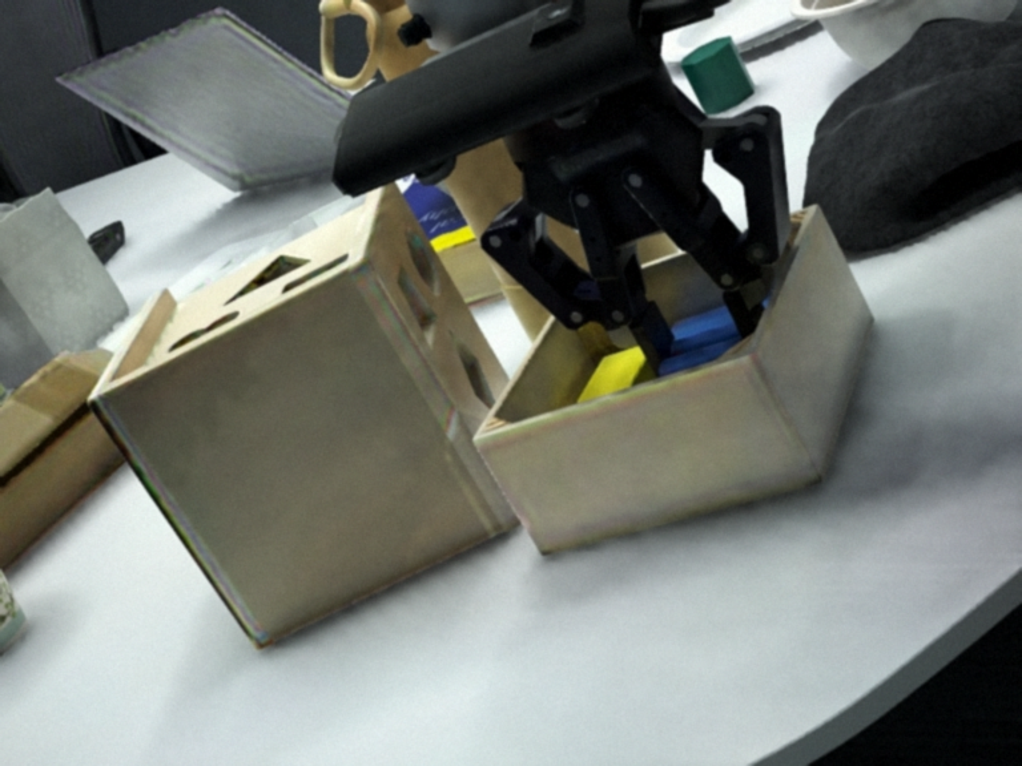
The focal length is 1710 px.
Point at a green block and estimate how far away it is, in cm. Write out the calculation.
Position in the image: (729, 80)
Endpoints: (692, 89), (743, 63)
Apparent size = sqrt((743 - 692)**2 + (89 - 63)**2) = 57 px
Actual size ~ 3.9 cm
Distance = focal length * actual size / apparent size = 1710 * 3.9 / 57 = 117.0 cm
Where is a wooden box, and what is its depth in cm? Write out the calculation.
Position in the image: (595, 490)
Endpoints: (496, 480), (874, 319)
Apparent size = sqrt((874 - 496)**2 + (480 - 319)**2) = 411 px
Actual size ~ 18.3 cm
Distance = focal length * actual size / apparent size = 1710 * 18.3 / 411 = 76.1 cm
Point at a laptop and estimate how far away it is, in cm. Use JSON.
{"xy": [172, 93], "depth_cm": 163.5}
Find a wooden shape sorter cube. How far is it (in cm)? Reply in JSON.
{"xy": [294, 430], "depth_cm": 74.6}
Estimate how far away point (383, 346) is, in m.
0.731
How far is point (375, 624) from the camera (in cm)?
75.1
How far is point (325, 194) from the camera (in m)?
1.608
